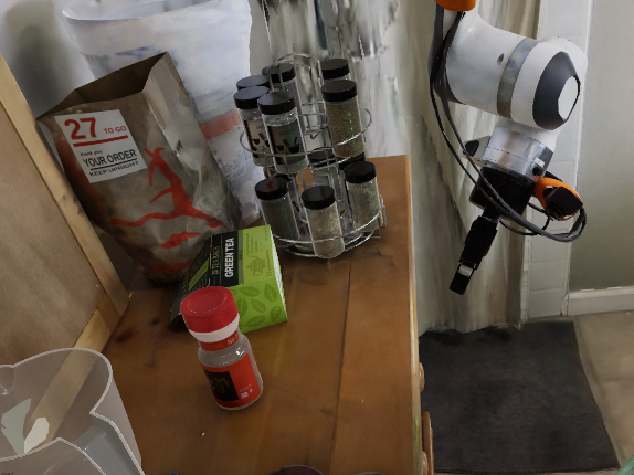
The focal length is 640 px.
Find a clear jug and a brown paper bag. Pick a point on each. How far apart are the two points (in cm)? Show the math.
Clear jug: pixel (75, 414), depth ≈ 64.8 cm
Brown paper bag: pixel (164, 210), depth ≈ 81.0 cm
Offset across the image ≈ 23.5 cm
Depth offset = 81.0 - 64.8 = 16.2 cm
Distance = √(offset across the image² + depth offset²) = √(23.5² + 16.2²) = 28.5 cm
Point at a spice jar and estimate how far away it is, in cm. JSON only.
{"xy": [367, 196], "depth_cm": 89.5}
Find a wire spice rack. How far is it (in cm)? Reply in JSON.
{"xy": [347, 229], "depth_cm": 92.9}
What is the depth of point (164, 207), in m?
0.81
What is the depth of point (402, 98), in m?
1.56
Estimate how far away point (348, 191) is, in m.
0.90
